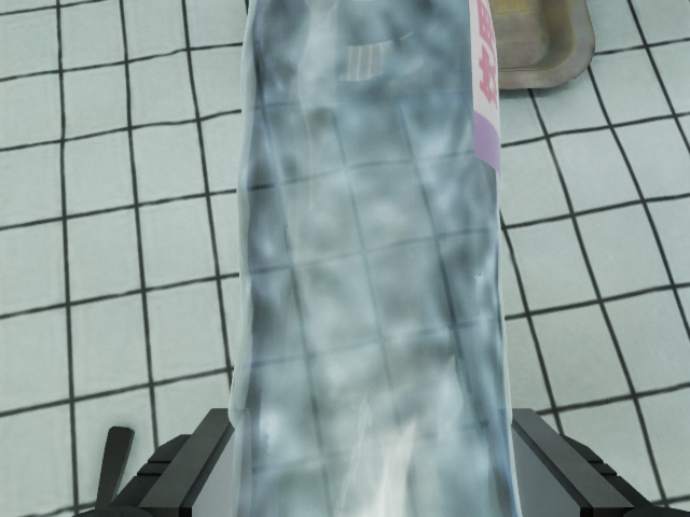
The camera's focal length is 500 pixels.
Operator: Where along the depth axis is the spoon located at (124, 437), counting from the camera? [inches] Number only.
Robot: 9
Operator: What is the distance between the camera and the spot at (534, 442)? [inches] Number only.
Robot: 3
Operator: Please report the distance between the lens and the spot at (580, 5). [inches] Number only.
Robot: 11
Operator: From the viewpoint of this shot, is the spot at (173, 508) under 1.2 inches away? Answer yes or no.
Robot: No.
Operator: Please estimate how far the spot at (534, 442) lies from the spoon located at (124, 437). [inches] Number only.
Robot: 8
